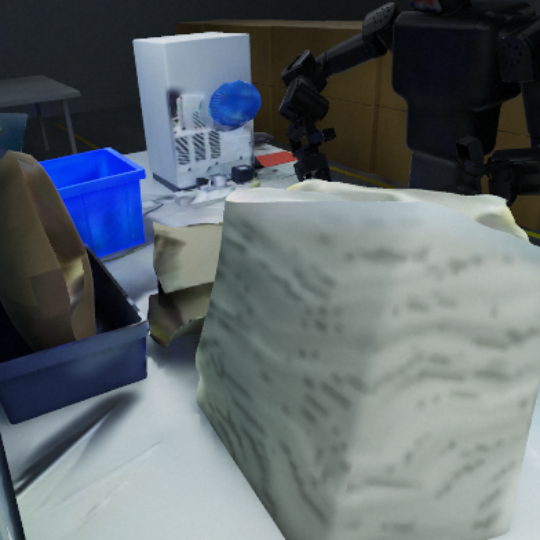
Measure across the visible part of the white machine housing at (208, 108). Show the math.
True size ≈ 41.6 cm
Edges: (143, 117), (261, 101)
Size in pixels = √((261 − 143)² + (117 − 101)²) = 119 px
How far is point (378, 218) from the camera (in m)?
0.569
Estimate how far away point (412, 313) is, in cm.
57.2
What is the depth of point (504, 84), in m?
1.350
